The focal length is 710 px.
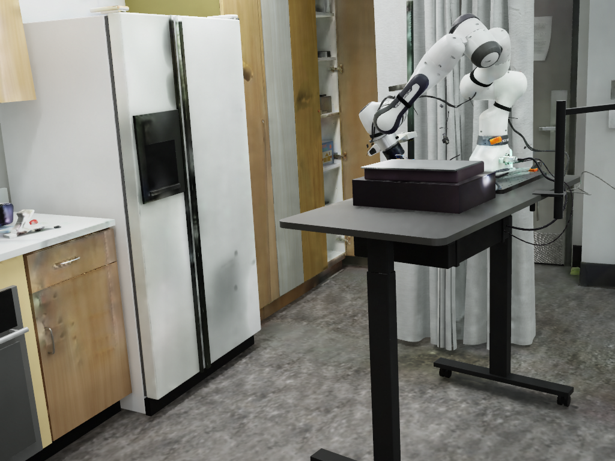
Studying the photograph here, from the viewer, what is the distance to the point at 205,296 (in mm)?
3327

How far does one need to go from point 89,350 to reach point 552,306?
8.623 ft

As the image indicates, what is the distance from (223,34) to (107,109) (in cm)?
75.6

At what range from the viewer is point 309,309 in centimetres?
432.2

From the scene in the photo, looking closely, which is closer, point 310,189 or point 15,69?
point 15,69

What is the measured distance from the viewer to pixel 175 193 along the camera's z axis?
3.063m

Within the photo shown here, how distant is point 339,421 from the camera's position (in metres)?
2.987

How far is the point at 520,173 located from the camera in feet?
9.358

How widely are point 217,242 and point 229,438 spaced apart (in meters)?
0.932

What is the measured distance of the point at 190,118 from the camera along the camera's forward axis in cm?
311.4

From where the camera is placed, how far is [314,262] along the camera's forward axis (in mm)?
4587

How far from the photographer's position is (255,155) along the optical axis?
389.3cm

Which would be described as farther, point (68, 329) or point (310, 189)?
point (310, 189)

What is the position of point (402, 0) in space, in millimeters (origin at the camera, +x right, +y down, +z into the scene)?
(445, -1084, 3359)

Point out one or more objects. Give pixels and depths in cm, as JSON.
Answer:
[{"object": "cabinet door", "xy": [99, 369], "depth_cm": 294.4}, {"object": "pantry door", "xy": [309, 159], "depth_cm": 444.5}, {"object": "kitchen drawer", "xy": [63, 257], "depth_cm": 273.2}, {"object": "black box", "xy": [484, 192], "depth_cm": 241.6}]

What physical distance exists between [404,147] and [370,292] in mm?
1390

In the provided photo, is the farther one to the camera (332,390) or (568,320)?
(568,320)

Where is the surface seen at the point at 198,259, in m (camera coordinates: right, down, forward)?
(-0.494, 0.132, 3.235)
